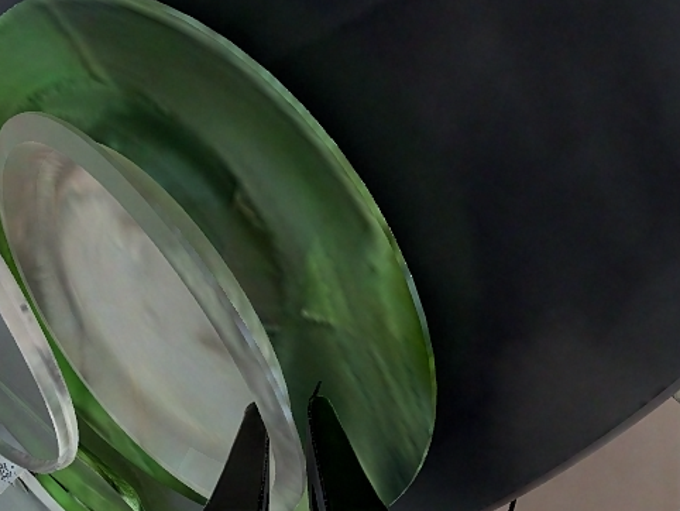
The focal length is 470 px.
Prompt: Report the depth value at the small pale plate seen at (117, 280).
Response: 0.123 meters.

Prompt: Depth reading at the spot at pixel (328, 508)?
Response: 0.066 meters.

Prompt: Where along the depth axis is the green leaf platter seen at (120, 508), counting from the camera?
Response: 0.311 meters.

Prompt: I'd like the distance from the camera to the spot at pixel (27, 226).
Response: 0.133 meters.

